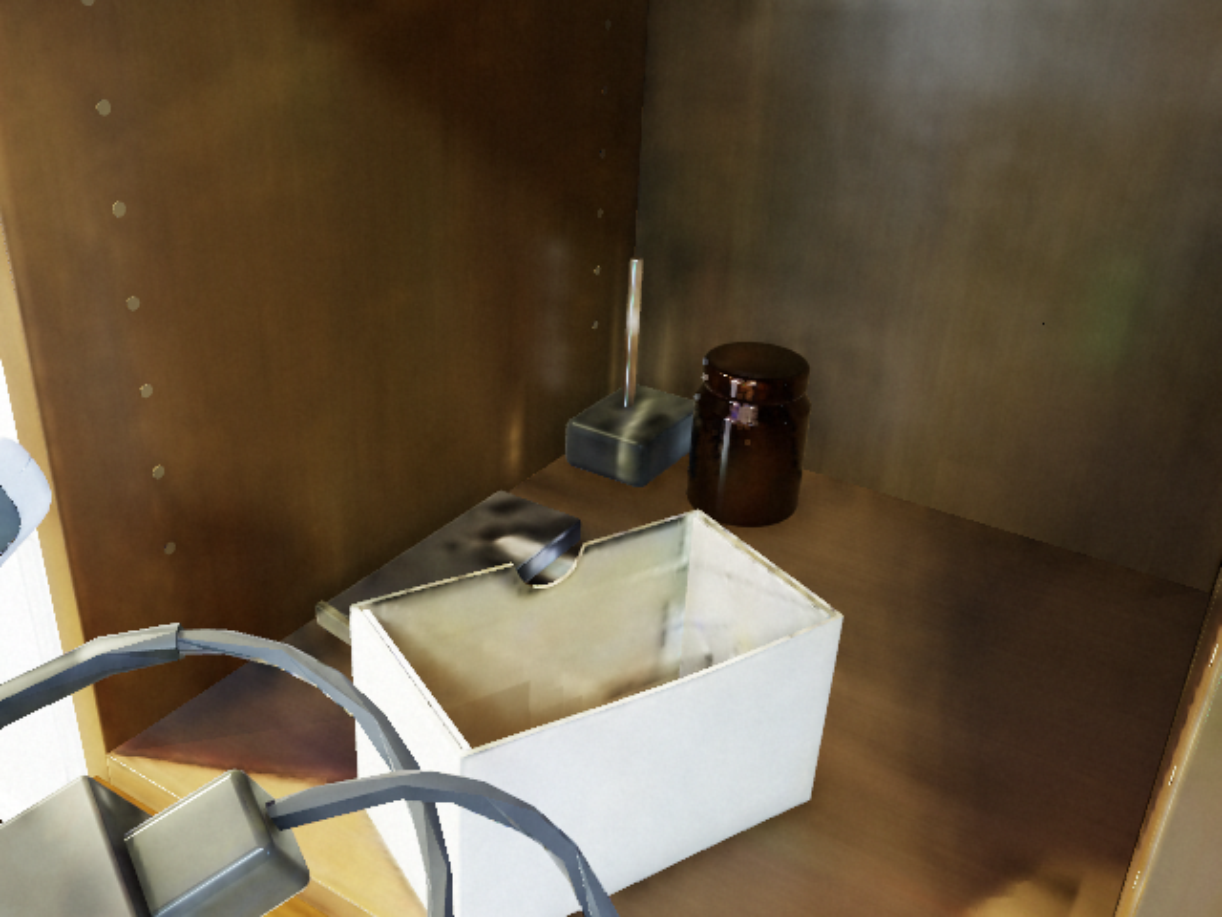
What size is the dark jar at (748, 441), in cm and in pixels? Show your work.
Actual size ≈ 9.5 cm
Endpoints: (741, 526), (758, 342)
Size in pixels = √((758 − 741)² + (526 − 342)²) = 185 px
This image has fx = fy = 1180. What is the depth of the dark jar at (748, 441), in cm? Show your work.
Distance = focal length × actual size ÷ size in pixels = 1180 × 9.5 ÷ 185 = 60.6 cm
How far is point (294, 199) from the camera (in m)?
0.44
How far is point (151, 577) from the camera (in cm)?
43.4
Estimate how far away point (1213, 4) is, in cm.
48.2
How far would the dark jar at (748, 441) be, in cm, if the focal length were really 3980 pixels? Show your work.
Distance = focal length × actual size ÷ size in pixels = 3980 × 9.5 ÷ 185 = 204.4 cm
